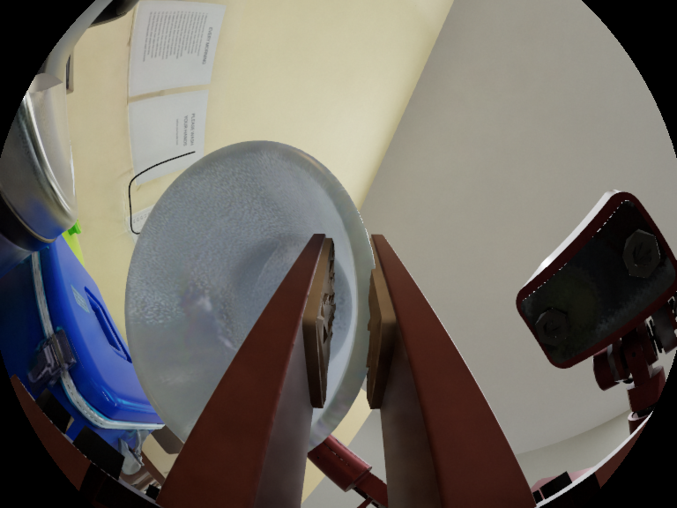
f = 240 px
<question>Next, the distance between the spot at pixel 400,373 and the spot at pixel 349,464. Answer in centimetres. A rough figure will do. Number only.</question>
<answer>46</answer>
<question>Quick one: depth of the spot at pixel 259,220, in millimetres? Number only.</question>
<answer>104</answer>
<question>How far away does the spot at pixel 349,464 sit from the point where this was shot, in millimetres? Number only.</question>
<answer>313</answer>
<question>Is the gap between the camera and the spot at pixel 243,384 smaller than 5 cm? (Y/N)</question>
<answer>Y</answer>
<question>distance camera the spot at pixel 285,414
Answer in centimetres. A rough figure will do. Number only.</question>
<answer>2</answer>
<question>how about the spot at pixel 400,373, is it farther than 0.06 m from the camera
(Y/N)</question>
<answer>N</answer>
